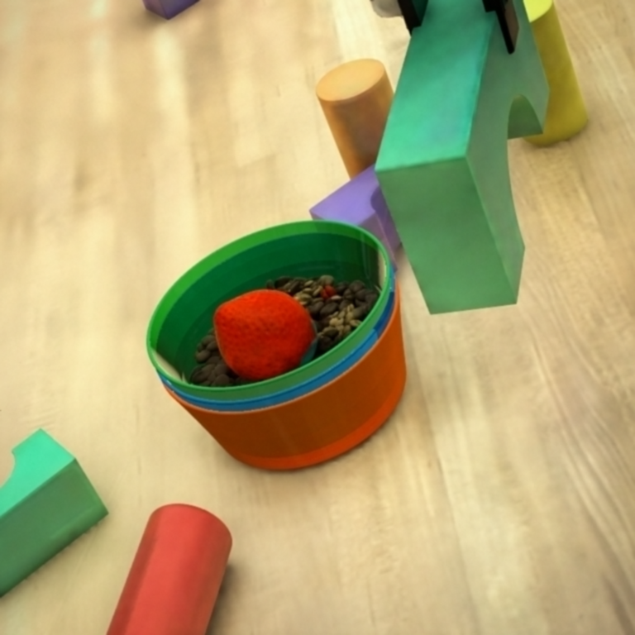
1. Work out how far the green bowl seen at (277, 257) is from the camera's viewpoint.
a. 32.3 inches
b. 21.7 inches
a. 32.3 inches
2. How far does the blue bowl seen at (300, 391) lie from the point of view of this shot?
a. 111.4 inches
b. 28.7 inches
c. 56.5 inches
b. 28.7 inches
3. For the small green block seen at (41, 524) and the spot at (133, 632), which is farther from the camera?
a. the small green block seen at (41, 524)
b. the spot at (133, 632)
a. the small green block seen at (41, 524)
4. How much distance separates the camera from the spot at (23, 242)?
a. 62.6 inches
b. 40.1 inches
b. 40.1 inches
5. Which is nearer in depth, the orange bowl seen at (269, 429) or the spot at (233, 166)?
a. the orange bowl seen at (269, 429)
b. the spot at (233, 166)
a. the orange bowl seen at (269, 429)
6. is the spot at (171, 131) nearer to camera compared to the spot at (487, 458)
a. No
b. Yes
a. No
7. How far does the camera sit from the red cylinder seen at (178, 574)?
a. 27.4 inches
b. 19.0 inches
a. 27.4 inches
